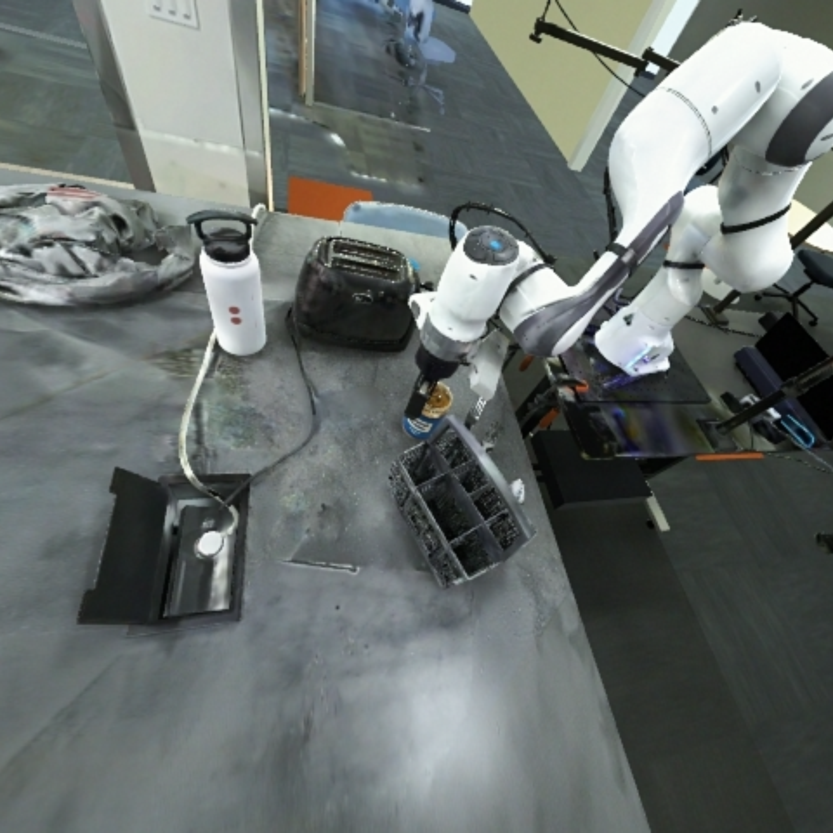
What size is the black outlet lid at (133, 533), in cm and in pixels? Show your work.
True size ~ 19.6 cm
Opposite edges: (111, 624), (147, 479)
Size in the image = sqrt((147 - 111)**2 + (624 - 479)**2) = 149 px
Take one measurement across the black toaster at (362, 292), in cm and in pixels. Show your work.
True size ~ 22.5 cm
Opposite edges: (349, 348), (375, 244)
Size in the image = sqrt((375 - 349)**2 + (348 - 244)**2) = 107 px
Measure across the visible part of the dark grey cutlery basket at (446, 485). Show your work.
True size ~ 24.2 cm
Opposite edges: (418, 444), (494, 567)
Size in the image = sqrt((494 - 418)**2 + (567 - 444)**2) = 145 px
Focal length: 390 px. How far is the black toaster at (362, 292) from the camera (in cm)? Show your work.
Distance from the camera = focal length * true size / size in the image = 390 * 22.5 / 107 = 82.0 cm
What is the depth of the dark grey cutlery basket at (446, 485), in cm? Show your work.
Distance from the camera = focal length * true size / size in the image = 390 * 24.2 / 145 = 65.1 cm
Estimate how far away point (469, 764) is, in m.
0.539
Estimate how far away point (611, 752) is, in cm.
59.3
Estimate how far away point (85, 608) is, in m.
0.459
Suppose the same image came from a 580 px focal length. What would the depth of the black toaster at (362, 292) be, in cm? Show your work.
Distance from the camera = focal length * true size / size in the image = 580 * 22.5 / 107 = 122.0 cm
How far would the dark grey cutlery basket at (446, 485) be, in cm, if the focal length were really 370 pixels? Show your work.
Distance from the camera = focal length * true size / size in the image = 370 * 24.2 / 145 = 61.8 cm
